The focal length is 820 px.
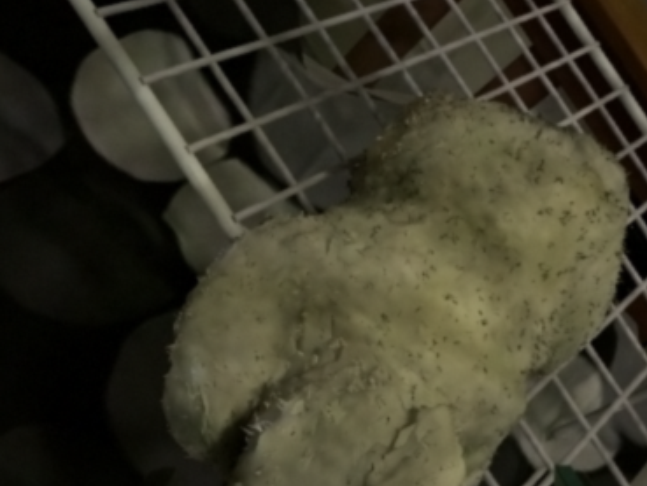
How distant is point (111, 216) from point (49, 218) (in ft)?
0.10

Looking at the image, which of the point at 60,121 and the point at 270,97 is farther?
the point at 270,97

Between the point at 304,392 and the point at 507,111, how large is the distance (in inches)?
4.42

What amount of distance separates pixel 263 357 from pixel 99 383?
0.17m

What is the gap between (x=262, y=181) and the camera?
1.506 ft

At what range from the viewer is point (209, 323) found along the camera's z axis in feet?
0.71

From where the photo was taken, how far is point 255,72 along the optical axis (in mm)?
473

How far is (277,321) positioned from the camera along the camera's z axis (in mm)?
215

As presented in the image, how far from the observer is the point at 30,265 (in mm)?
378

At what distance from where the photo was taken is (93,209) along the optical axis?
0.41m

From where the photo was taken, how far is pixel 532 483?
0.51 m

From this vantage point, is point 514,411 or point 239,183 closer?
point 514,411

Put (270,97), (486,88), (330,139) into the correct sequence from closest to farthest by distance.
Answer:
(330,139) → (270,97) → (486,88)

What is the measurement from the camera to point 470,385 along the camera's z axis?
0.21 meters

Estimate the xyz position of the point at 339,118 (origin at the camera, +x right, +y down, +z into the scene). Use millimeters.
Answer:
(10, -74, 492)

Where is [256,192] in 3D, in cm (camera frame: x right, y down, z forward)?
(-3.6, -2.8, 45.5)

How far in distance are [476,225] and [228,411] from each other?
81 millimetres
